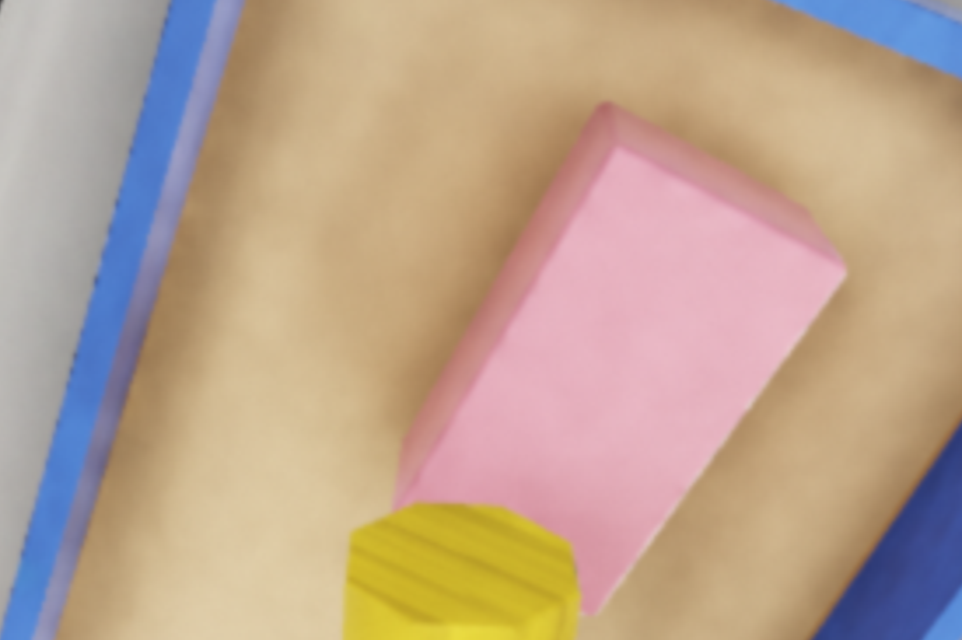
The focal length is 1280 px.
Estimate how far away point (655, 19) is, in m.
0.10
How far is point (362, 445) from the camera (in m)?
0.12
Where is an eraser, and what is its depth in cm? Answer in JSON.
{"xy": [634, 218], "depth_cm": 9.2}
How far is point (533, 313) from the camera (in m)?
0.10
